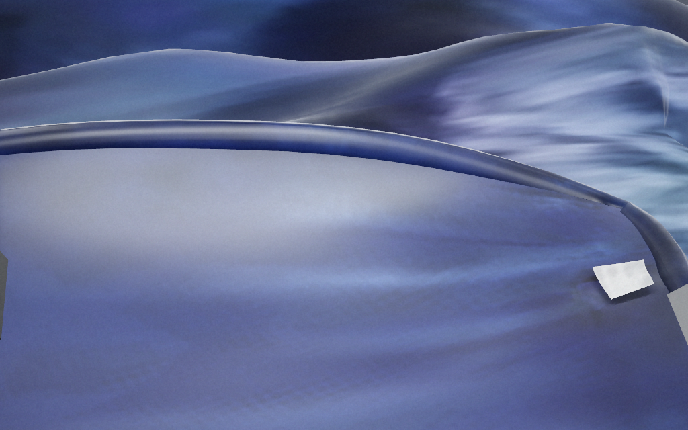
Input: If I'm looking through this camera, how far away is the spot at pixel <531, 81>? (Unit: centimeters) Round it.
Output: ~100 centimetres
Input: If I'm looking through this camera, how far away is the spot at pixel <268, 62>? (Unit: centimeters) Round it.
Output: ~109 centimetres
Input: If I'm looking through this camera, how far away is the spot at pixel <469, 178>? (Unit: centimeters) Round it.
Output: ~81 centimetres
